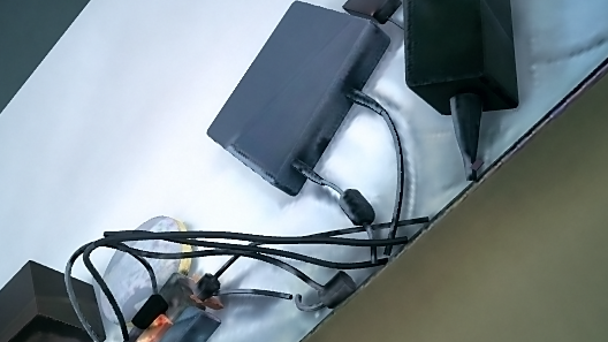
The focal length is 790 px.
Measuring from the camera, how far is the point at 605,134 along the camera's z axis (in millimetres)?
450

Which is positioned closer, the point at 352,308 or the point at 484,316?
the point at 484,316

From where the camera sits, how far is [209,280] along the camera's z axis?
61.4 centimetres

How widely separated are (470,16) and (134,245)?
0.37 m

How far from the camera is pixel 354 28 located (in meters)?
0.62

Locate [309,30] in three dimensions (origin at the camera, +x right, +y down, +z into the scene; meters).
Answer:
(0.004, -0.118, 0.660)

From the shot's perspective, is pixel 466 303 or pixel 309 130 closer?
pixel 466 303

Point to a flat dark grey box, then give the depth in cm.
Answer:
(326,55), 62.8 cm

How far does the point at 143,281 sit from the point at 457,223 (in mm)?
303

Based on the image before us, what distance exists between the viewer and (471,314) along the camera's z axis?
45.8 centimetres

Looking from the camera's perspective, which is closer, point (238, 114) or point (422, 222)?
point (422, 222)

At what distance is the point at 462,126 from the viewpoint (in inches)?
19.91

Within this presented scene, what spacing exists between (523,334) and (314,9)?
0.34 m

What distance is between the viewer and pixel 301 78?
638mm

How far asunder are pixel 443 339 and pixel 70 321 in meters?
0.38

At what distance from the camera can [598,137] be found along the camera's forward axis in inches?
17.81

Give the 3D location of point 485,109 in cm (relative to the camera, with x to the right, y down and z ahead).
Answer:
(11.9, -4.0, 52.5)

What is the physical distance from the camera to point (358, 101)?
0.60 m
